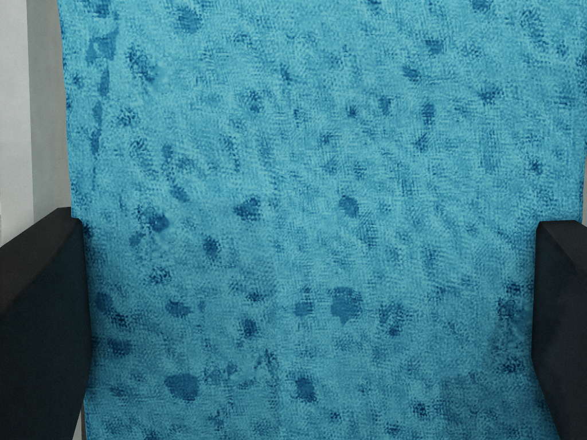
Guess how far the surface at (175,7) is from the lens. About 7.3 centimetres
Need depth of the surface at (336,278) from the camera. About 7.9 centimetres
Tell me the distance between the camera and the surface at (534,294). About 7.9 centimetres
From the camera's point of view, is the surface at (10,218) more than 20 centimetres away? No
What's the depth of the surface at (180,280) in this frame? About 7.9 centimetres
How far into the scene is the surface at (511,140), counting from the camera? About 7.6 centimetres
Give the depth of the surface at (478,351) relative to the camera. About 8.0 centimetres
